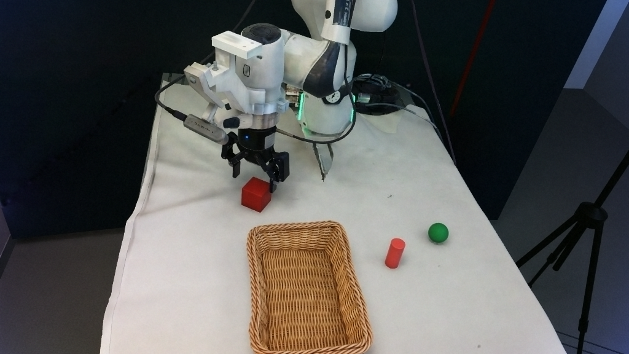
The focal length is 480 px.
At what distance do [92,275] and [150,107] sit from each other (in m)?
0.68

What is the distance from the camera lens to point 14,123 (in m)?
1.52

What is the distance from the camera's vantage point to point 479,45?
163.0 centimetres

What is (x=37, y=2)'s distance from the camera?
1321mm

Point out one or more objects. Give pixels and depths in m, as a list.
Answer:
- red cube [258, 192]: 1.044 m
- red cylinder [392, 260]: 0.974 m
- brown wicker basket [311, 308]: 0.870 m

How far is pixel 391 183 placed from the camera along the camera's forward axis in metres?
1.21

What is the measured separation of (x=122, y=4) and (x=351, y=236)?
942 mm

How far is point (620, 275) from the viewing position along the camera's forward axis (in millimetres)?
2122

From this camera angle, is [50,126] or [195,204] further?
[50,126]

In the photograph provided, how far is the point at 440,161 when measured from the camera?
130.7cm

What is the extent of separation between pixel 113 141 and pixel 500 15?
53.28 inches

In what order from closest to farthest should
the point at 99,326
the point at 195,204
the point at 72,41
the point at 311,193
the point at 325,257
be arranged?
the point at 325,257 → the point at 195,204 → the point at 311,193 → the point at 72,41 → the point at 99,326

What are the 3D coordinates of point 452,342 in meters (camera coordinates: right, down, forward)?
(0.248, 0.296, 0.870)

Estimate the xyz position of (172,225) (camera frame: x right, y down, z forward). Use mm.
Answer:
(-294, 101, 1004)

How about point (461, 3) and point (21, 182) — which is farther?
point (21, 182)

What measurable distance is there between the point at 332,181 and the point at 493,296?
443 mm

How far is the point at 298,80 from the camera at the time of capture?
909 mm

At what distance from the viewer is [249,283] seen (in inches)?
36.03
